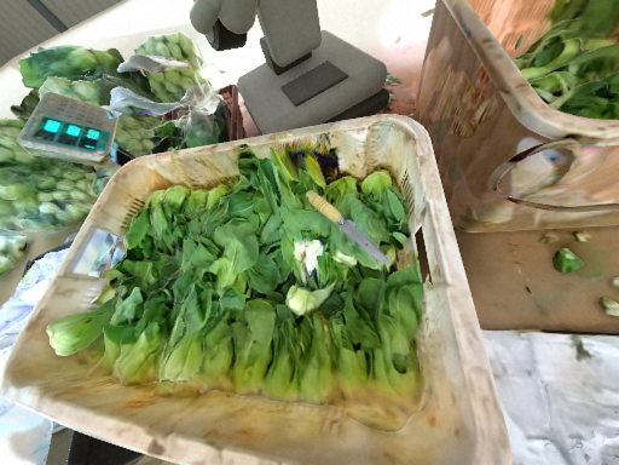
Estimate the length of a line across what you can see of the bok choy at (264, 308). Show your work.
True size: about 46.4 cm
Edges: (251, 397), (290, 145)
Size in pixels = sqrt((290 - 251)^2 + (397 - 145)^2) = 255 px
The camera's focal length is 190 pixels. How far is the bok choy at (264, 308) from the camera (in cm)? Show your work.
Depth = focal length * true size / size in pixels = 190 * 46.4 / 255 = 34.6 cm
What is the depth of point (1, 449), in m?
0.290
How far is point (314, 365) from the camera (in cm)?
30.1
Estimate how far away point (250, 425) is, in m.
0.227
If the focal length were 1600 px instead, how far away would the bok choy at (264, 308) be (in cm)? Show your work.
Depth = focal length * true size / size in pixels = 1600 * 46.4 / 255 = 291.1 cm
